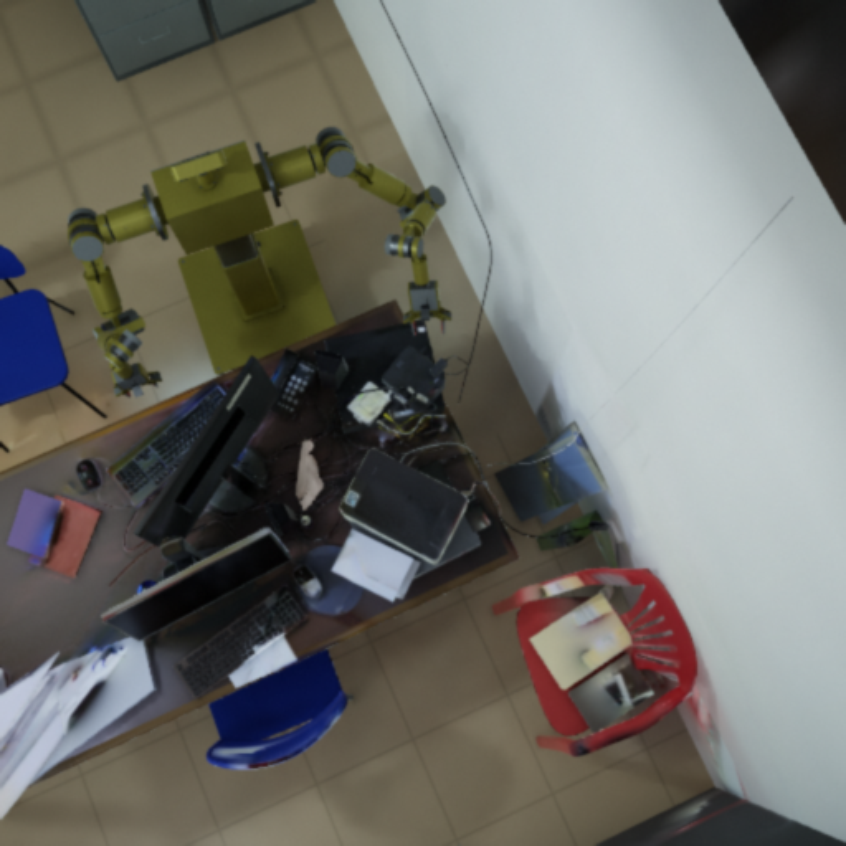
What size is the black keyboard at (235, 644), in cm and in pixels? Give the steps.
Actual span ≈ 44.2 cm
Opposite edges: (183, 683), (297, 600)
Span in pixels = √((297 - 183)² + (683 - 600)²) = 141 px
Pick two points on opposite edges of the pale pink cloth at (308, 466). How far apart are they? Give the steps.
Actual span ≈ 21.9 cm
Opposite edges: (308, 441), (308, 507)
Span in pixels = 507 - 441 = 66 px
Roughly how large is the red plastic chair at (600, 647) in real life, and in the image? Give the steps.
Actual span ≈ 56.1 cm
Opposite edges: (575, 571), (630, 736)
Span in pixels = √((630 - 575)² + (736 - 571)²) = 174 px
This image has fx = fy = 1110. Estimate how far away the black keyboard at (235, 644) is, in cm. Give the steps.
Distance = focal length · actual span / span in pixels = 1110 · 44.2 / 141 = 348.0 cm
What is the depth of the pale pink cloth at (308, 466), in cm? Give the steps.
Distance = focal length · actual span / span in pixels = 1110 · 21.9 / 66 = 368.3 cm
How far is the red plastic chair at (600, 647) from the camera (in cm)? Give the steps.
Distance = focal length · actual span / span in pixels = 1110 · 56.1 / 174 = 357.9 cm
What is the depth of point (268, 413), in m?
3.764
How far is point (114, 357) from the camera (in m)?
3.254
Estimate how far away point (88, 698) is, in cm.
352.6
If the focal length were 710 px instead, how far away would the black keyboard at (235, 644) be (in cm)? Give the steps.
Distance = focal length · actual span / span in pixels = 710 · 44.2 / 141 = 222.6 cm
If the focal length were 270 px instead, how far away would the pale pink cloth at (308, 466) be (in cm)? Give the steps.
Distance = focal length · actual span / span in pixels = 270 · 21.9 / 66 = 89.6 cm
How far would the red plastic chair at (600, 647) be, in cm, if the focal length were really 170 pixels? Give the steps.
Distance = focal length · actual span / span in pixels = 170 · 56.1 / 174 = 54.8 cm
